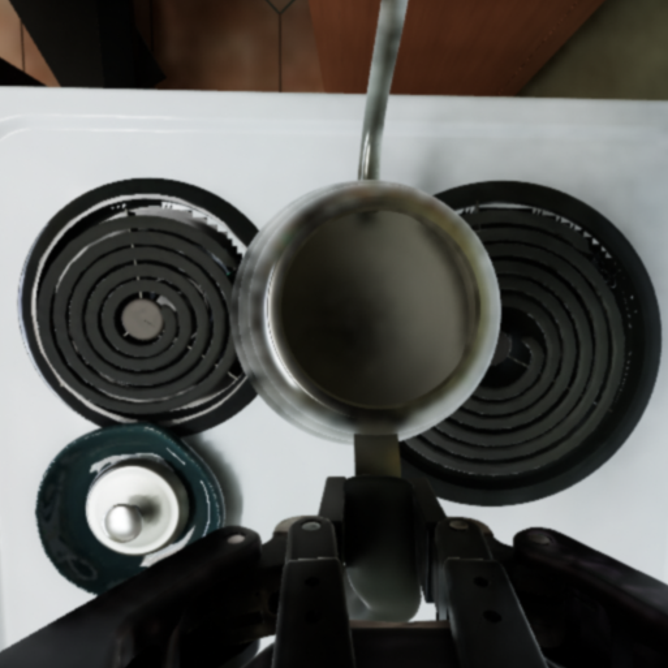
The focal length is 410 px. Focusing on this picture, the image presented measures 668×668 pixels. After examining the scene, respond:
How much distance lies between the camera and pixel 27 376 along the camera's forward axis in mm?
318

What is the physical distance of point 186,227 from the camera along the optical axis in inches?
11.36

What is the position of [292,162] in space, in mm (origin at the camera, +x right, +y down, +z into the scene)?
(-28, -124, 288)

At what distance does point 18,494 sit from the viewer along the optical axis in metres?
0.331

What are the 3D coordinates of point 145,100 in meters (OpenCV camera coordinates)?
(-0.128, -0.162, 0.281)

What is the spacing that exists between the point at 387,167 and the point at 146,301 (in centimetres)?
19.7

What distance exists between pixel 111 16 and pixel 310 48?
19.31 inches

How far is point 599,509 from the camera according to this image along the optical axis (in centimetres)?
31.6

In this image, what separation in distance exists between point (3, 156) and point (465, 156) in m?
0.328

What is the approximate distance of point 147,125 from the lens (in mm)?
286

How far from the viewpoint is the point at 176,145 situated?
29.0 centimetres

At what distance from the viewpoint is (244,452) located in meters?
0.320

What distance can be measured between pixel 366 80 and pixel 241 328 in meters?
0.917

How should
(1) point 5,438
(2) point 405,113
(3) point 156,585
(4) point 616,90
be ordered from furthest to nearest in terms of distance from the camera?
(4) point 616,90
(1) point 5,438
(2) point 405,113
(3) point 156,585

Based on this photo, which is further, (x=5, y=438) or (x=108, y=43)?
(x=108, y=43)

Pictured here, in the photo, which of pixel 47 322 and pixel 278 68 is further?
pixel 278 68

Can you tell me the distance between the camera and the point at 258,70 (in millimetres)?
1112

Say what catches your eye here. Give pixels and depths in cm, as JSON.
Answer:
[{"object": "kettle lid", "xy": [134, 496], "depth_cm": 31.1}, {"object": "silver gooseneck kettle", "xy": [354, 361], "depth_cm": 23.8}]
